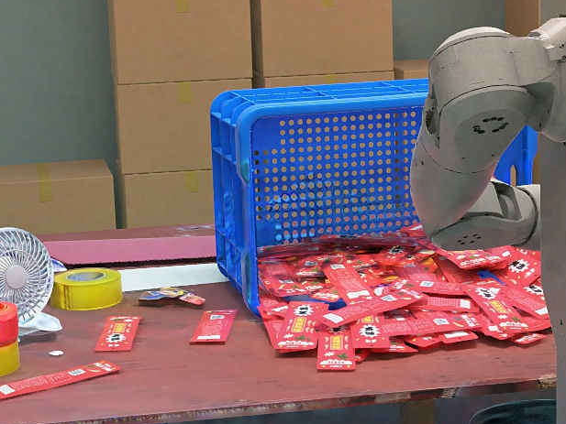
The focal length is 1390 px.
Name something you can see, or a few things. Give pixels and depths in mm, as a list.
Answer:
- tipped blue crate (229,184): 2924 mm
- red packet (409,271): 2887 mm
- white desk fan (28,273): 2632 mm
- yellow tape roll (81,284): 2888 mm

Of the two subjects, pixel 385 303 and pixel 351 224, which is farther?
pixel 351 224

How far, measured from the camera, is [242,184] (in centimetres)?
282.7

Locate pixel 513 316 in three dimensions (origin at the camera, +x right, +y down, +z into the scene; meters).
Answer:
(0.431, 0.196, 2.606)

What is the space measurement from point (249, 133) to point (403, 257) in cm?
48.0

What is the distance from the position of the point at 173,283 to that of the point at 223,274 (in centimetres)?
11.2

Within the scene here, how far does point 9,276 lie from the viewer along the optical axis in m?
2.60

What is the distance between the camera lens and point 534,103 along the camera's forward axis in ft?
5.54

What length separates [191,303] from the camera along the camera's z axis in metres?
2.88

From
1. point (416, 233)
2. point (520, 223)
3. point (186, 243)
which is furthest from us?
point (186, 243)

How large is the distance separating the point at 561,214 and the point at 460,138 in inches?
8.01

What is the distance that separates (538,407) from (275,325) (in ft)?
1.94

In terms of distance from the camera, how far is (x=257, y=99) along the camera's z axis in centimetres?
290.5

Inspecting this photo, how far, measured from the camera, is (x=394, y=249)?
299.4 cm

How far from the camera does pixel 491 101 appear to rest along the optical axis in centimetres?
165.4

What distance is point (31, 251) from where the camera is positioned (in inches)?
105.08

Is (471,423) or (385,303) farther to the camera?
(385,303)

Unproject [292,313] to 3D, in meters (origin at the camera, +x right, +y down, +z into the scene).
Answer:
(0.018, 0.195, 2.673)
